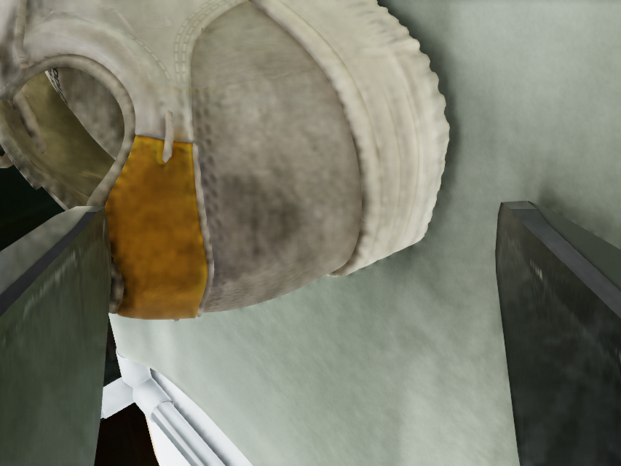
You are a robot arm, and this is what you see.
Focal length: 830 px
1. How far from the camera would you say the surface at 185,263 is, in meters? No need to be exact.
0.14 meters from the camera.
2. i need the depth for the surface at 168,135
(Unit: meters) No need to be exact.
Close to 0.14 meters.
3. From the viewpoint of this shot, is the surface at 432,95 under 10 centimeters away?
No.
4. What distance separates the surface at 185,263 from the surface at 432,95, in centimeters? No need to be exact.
Best guess: 6 centimeters.
